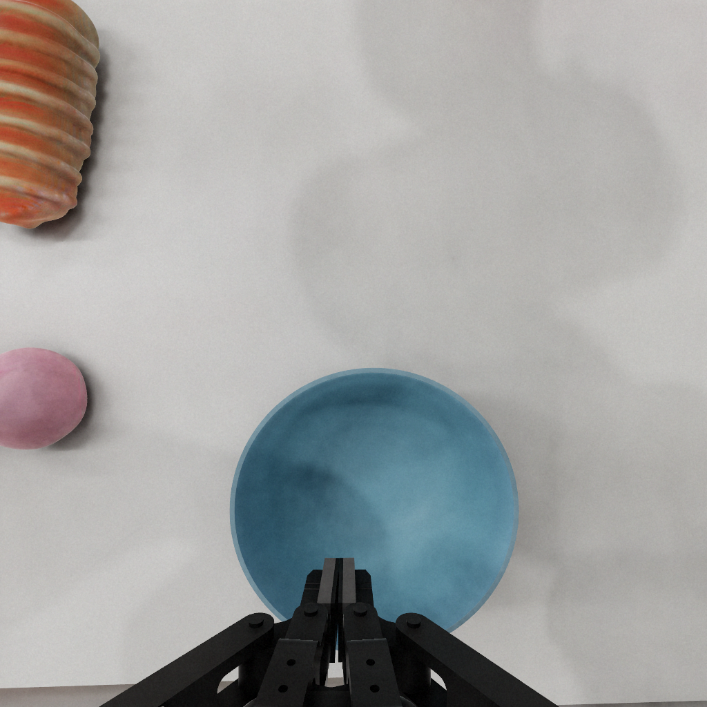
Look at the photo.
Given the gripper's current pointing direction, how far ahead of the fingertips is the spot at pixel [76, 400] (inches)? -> 3.5 in
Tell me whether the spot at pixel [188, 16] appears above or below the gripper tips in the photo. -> above
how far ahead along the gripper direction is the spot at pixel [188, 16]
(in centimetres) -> 10.8 cm
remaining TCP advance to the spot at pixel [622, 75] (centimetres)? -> 10.7 cm
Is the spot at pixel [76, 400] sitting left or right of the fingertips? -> left
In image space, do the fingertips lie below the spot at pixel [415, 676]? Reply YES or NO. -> NO
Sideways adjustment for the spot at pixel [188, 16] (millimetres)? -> 110 mm left
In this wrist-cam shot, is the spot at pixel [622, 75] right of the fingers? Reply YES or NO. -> YES
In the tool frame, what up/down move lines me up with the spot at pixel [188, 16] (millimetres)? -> 341 mm up
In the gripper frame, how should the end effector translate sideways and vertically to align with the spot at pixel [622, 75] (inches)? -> 7.7 in right and 11.7 in up
